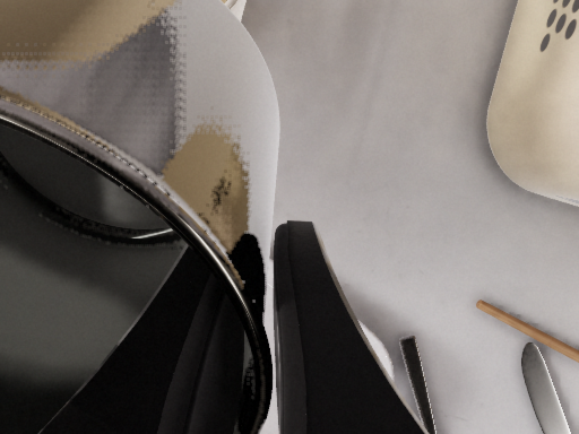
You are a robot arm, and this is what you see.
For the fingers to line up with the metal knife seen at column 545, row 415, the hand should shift 161 millimeters to the right.
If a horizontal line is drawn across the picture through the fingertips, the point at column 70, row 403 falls below it.
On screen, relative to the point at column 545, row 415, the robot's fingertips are higher.
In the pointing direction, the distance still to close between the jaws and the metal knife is 136 millimeters.
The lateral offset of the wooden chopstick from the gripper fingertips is 159 millimeters to the right.
